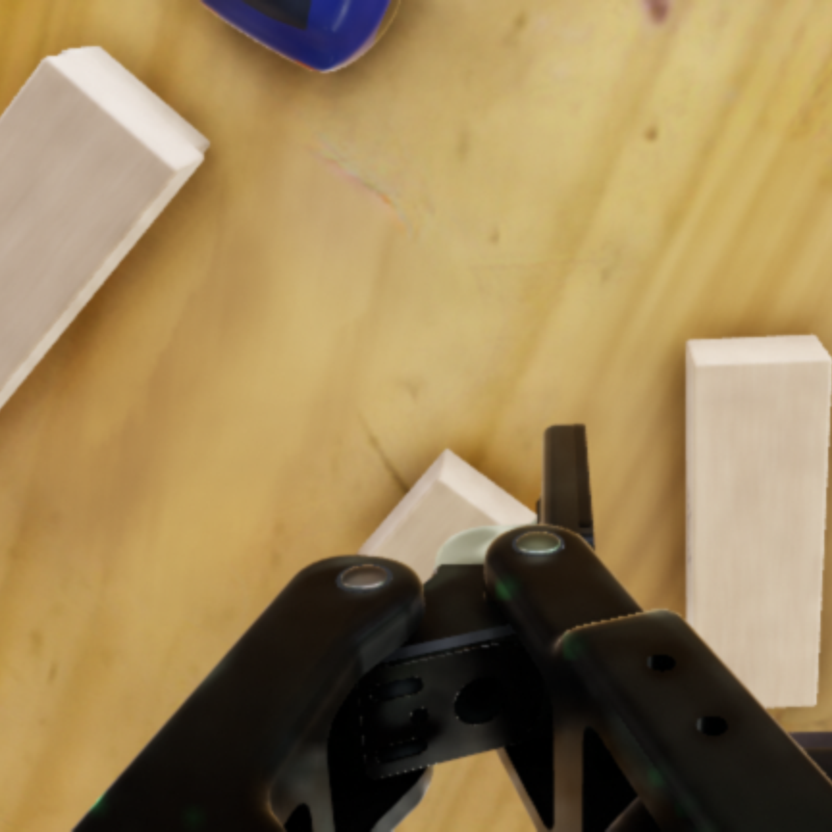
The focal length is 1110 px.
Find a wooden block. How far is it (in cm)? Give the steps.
Pixel: (744, 569)
Edges: (685, 521), (823, 521)
Apparent size = 823 - 685 = 138 px
True size: about 2.6 cm
Distance = focal length * true size / apparent size = 1110 * 2.6 / 138 = 20.9 cm
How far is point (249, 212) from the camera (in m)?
0.206
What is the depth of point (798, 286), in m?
0.210
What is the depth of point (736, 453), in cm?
20.6
